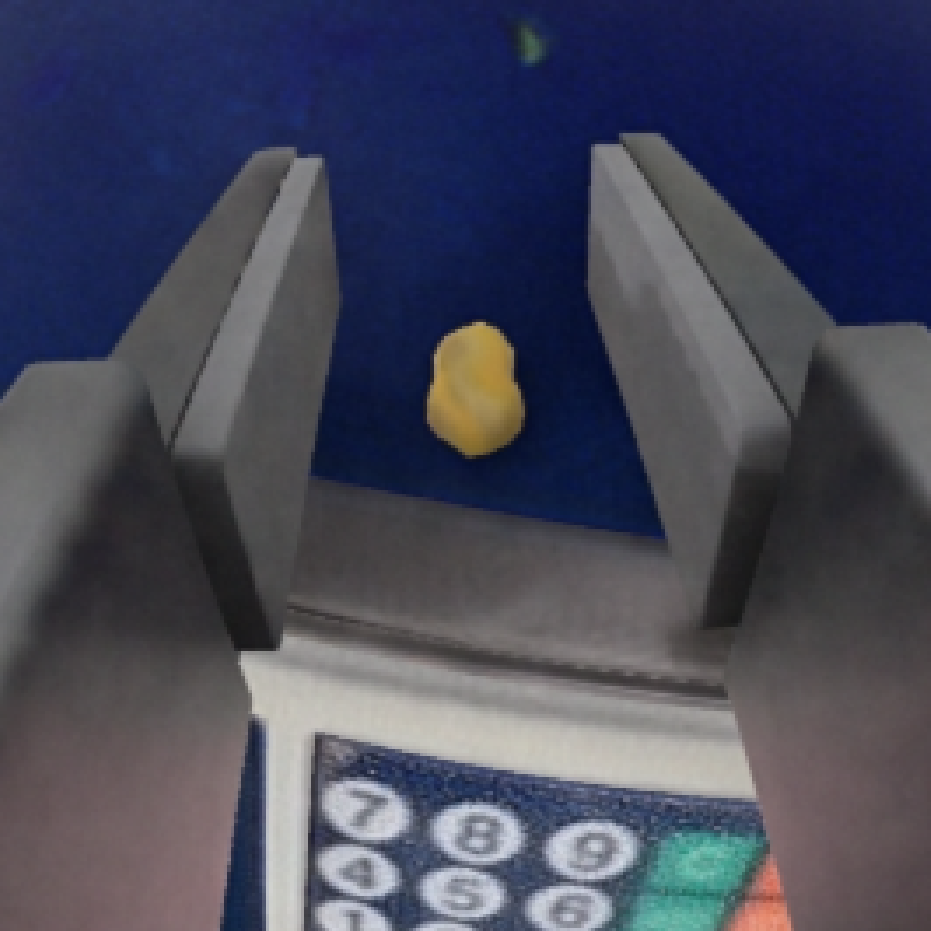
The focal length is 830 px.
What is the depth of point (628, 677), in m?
0.09
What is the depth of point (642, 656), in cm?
9.0
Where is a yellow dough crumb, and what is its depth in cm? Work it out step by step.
Pixel: (463, 397)
Edge pixels: (476, 325), (476, 455)
Apparent size = 455 - 325 = 130 px
Physical size: about 1.5 cm
Depth = focal length * physical size / apparent size = 830 * 1.5 / 130 = 9.6 cm
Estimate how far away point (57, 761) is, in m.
0.03
